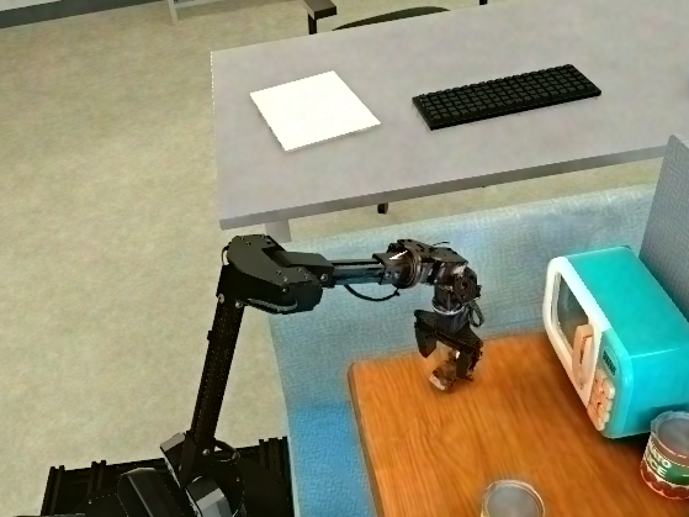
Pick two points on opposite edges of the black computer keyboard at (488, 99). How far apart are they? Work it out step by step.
Real span ≈ 36.1 cm
Endpoints: (420, 113), (589, 79)
Apparent span = sqrt((589 - 420)^2 + (113 - 79)^2) = 172 px
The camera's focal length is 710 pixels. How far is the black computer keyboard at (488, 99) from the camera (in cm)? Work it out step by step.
Depth = focal length * real span / apparent span = 710 * 36.1 / 172 = 149.0 cm
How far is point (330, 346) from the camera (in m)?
1.168
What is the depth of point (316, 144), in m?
1.469
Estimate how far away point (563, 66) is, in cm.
153.3
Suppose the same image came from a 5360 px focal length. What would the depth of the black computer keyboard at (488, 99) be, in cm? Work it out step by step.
Depth = focal length * real span / apparent span = 5360 * 36.1 / 172 = 1125.0 cm
